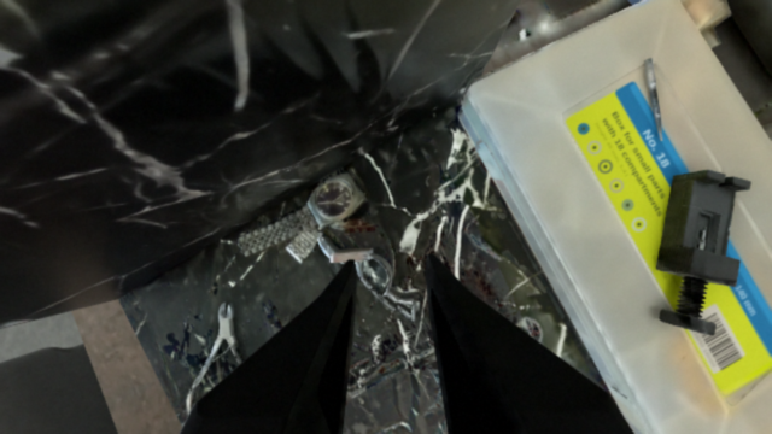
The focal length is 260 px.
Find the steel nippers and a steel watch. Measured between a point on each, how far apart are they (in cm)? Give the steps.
Steel nippers: at (224, 322), depth ~ 21.4 cm
Steel watch: at (338, 188), depth ~ 20.6 cm
Difference across the image ~ 14.3 cm
Depth difference = 21.4 - 20.6 = 0.8 cm
Total distance = sqrt(difference across the image**2 + depth difference**2) = sqrt(14.3**2 + 0.8**2) = 14.3 cm
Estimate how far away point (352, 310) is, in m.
0.11
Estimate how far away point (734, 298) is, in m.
0.15
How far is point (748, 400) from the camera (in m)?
0.15
